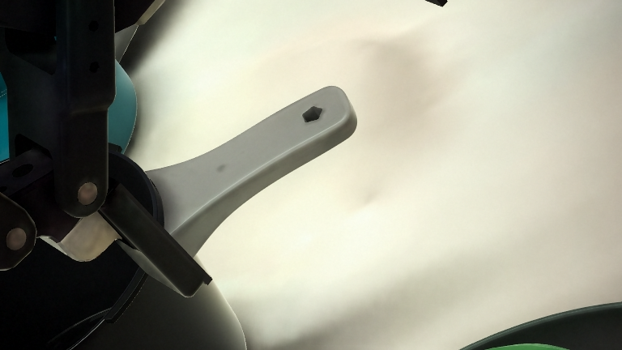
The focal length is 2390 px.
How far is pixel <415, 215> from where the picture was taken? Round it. 0.84 m
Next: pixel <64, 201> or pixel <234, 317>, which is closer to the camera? pixel <64, 201>
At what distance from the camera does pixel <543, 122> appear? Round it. 0.84 m
